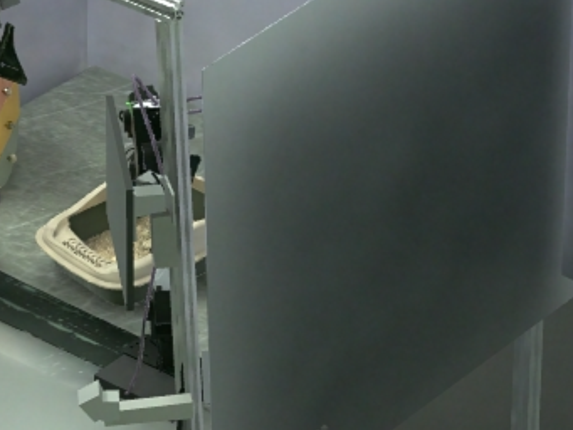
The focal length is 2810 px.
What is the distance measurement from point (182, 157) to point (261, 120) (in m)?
0.136

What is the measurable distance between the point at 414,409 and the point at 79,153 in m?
0.976

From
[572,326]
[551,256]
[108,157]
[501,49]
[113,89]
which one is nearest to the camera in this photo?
[108,157]

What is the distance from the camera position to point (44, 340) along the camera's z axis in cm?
503.4

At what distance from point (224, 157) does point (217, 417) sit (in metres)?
0.476

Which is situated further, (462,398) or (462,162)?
(462,398)

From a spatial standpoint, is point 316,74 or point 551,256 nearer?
point 316,74

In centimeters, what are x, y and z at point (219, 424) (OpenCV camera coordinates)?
(-10.8, 33.6, 451.2)

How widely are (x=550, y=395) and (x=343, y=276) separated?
1585mm

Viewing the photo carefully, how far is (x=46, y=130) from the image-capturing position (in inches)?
223.73

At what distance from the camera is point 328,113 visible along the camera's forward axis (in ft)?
14.665

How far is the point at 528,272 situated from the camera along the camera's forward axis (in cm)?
519.1

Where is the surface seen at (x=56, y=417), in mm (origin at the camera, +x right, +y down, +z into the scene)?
(-396, 349, 4841)

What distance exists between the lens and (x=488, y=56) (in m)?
4.816

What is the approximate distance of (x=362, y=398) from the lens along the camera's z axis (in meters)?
4.878

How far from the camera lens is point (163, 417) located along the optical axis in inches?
173.21

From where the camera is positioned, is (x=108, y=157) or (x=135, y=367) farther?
(x=135, y=367)

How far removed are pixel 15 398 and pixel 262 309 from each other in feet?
1.968

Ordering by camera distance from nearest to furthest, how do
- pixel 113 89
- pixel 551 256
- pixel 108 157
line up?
pixel 108 157 → pixel 551 256 → pixel 113 89

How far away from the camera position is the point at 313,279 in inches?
181.55

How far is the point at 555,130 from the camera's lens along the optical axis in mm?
5093

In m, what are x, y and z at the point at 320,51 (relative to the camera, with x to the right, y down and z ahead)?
(0.052, -0.256, 4.386)

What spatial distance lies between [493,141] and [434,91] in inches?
10.15
